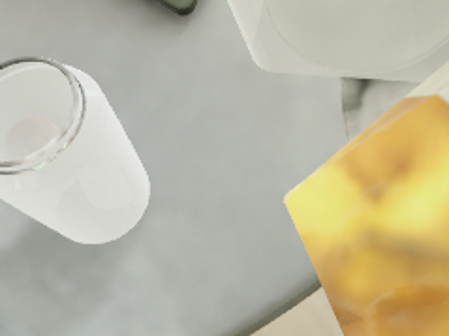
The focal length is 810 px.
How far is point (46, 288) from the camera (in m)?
0.574
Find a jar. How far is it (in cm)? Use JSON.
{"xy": [10, 124], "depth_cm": 56.7}
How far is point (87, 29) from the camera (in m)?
0.690
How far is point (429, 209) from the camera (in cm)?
23.4
